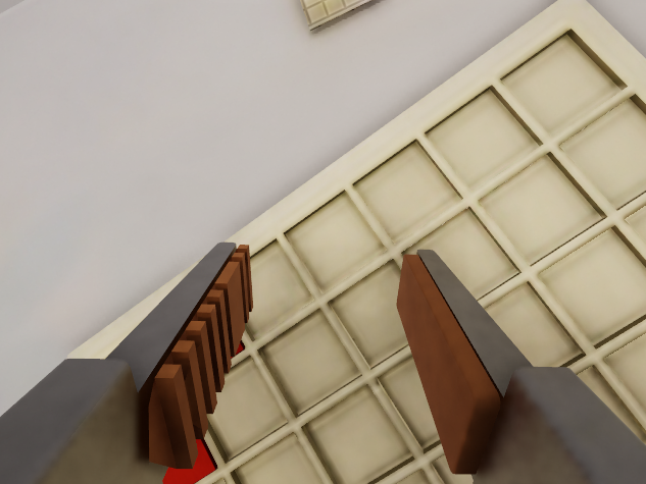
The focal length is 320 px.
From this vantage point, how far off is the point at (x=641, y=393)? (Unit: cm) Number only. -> 8.4
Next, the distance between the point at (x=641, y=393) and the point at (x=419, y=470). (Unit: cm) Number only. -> 6.7
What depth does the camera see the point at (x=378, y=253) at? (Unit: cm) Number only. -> 10.5
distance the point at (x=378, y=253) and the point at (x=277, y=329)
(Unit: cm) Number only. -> 4.3
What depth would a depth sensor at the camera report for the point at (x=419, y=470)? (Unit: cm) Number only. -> 9.5
